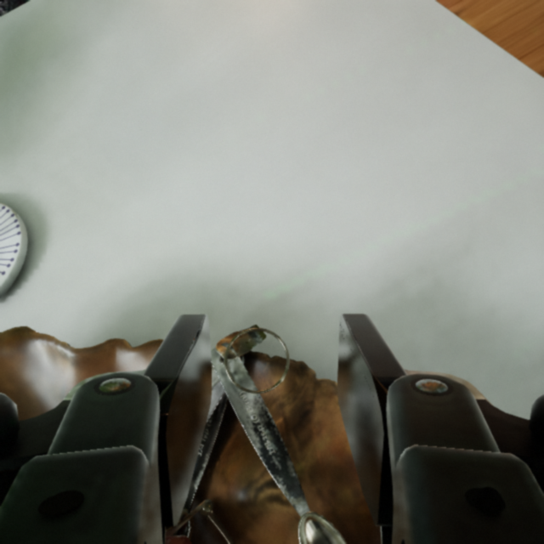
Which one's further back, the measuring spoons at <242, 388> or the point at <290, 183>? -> The point at <290, 183>.
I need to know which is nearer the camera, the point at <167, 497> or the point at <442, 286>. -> The point at <167, 497>.
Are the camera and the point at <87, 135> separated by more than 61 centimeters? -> No.
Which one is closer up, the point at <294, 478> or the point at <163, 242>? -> The point at <294, 478>.
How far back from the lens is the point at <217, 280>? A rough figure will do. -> 32 centimeters.
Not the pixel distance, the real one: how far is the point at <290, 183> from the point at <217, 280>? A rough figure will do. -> 9 centimeters.
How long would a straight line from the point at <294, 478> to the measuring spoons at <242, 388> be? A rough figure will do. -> 4 centimeters.
